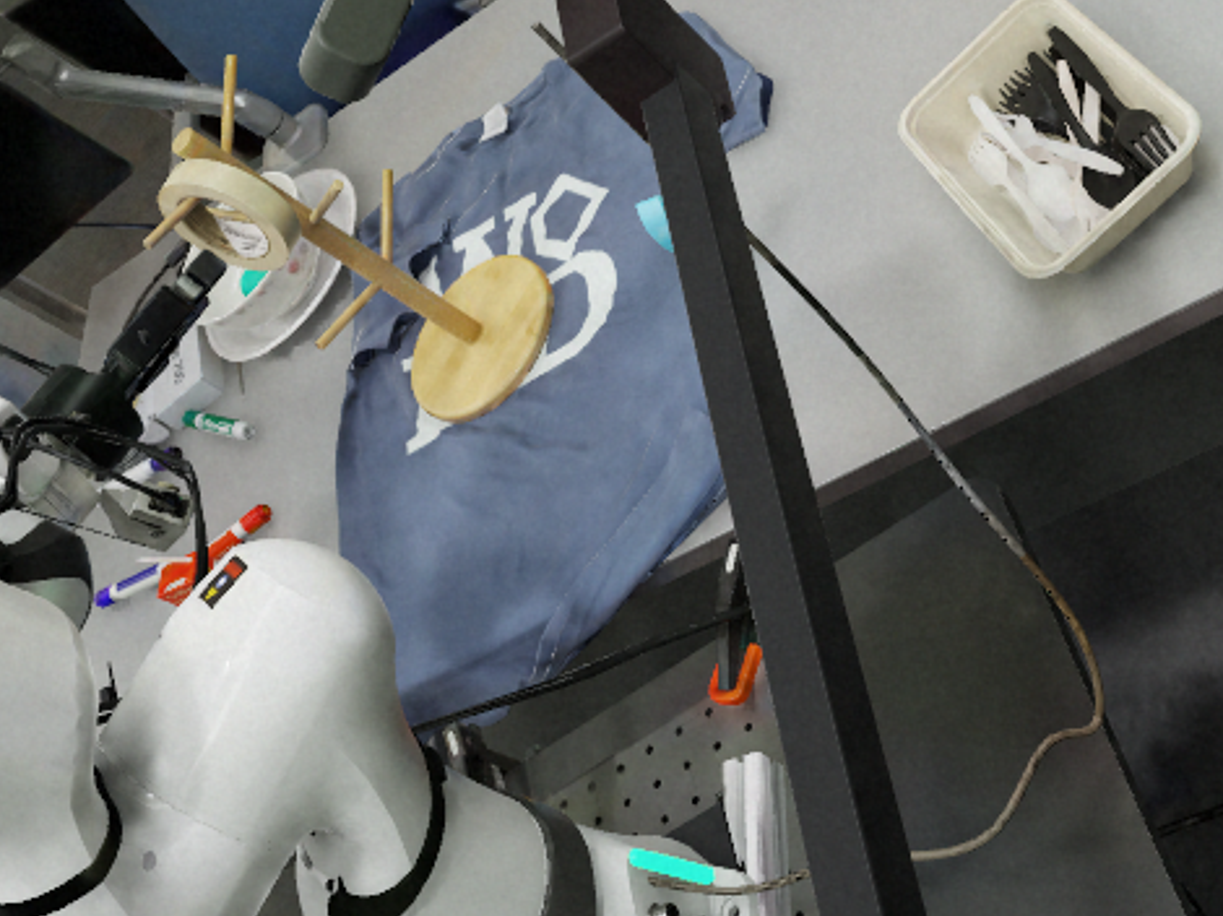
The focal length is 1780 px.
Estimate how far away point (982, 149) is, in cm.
128.6
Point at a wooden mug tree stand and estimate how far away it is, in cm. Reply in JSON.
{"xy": [480, 321], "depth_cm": 159.0}
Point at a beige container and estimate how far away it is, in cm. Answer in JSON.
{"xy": [1010, 37], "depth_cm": 129.9}
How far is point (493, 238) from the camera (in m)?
1.67
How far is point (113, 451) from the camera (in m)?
1.21
